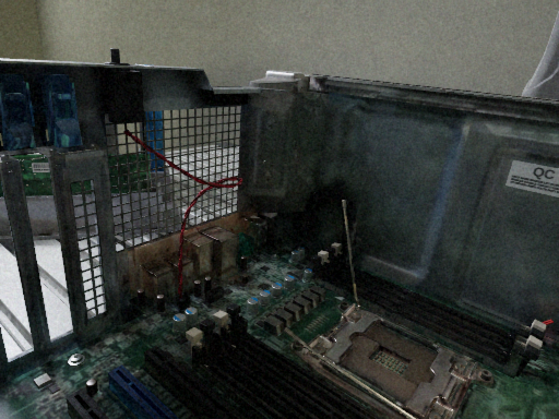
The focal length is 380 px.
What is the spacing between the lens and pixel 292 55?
1.255m

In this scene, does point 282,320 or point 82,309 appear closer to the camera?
point 82,309

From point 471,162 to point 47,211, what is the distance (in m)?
0.370

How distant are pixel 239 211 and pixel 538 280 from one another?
0.735ft

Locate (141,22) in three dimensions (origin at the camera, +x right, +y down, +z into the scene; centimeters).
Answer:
(-61.0, -82.7, 169.7)

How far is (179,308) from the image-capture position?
0.853 feet

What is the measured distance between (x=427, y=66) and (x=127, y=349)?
102.5cm

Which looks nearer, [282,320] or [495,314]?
[282,320]

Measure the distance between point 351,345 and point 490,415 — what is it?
78 mm

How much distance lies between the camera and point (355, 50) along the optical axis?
1.118 m

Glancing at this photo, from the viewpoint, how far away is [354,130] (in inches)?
12.02

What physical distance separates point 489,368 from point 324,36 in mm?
1124

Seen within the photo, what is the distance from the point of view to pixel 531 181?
240 mm

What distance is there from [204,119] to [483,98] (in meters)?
1.452

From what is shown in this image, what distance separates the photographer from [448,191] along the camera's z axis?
0.273 m

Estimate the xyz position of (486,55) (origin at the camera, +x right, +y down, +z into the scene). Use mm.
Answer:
(495, -369, 918)

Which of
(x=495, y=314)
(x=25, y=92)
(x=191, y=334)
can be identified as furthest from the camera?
(x=495, y=314)

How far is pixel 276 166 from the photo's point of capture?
321 millimetres

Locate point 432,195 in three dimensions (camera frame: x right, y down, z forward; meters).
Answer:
(0.113, -0.010, 0.282)

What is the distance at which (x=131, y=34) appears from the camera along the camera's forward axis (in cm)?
176.2

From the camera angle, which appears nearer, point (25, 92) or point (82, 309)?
point (25, 92)

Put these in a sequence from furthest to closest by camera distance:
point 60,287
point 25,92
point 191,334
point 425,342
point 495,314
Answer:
point 60,287, point 495,314, point 425,342, point 191,334, point 25,92

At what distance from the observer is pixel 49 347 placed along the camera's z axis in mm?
210
